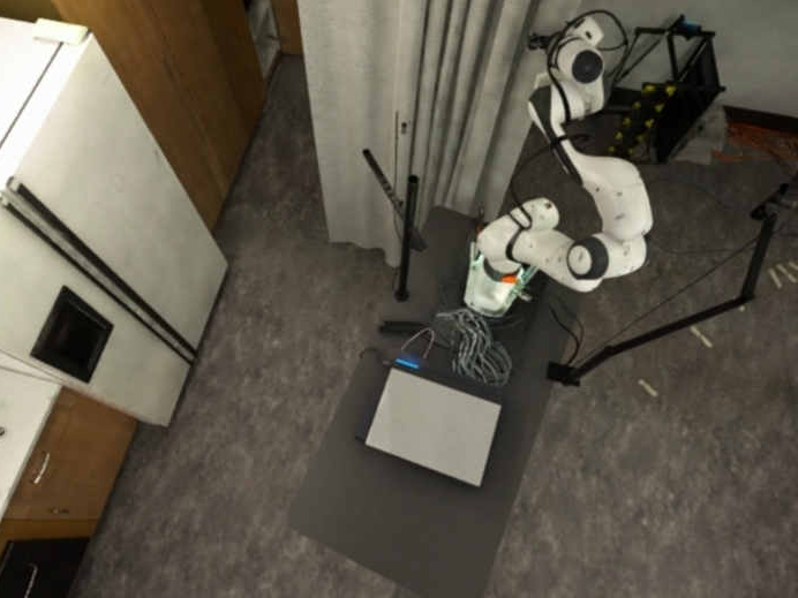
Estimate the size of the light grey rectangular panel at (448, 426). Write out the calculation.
Actual size: about 34.0 cm
Edge pixels: (379, 401), (491, 442)
Size in the image = sqrt((491 - 379)^2 + (442 - 401)^2) = 119 px
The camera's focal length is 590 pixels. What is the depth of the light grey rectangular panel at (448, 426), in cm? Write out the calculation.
Distance from the camera = focal length * actual size / size in the image = 590 * 34.0 / 119 = 168.6 cm
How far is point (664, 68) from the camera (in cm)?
313.2
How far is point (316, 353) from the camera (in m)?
2.968
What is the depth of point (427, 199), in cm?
255.2
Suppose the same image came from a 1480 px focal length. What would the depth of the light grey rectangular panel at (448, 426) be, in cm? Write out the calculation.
Distance from the camera = focal length * actual size / size in the image = 1480 * 34.0 / 119 = 422.9 cm
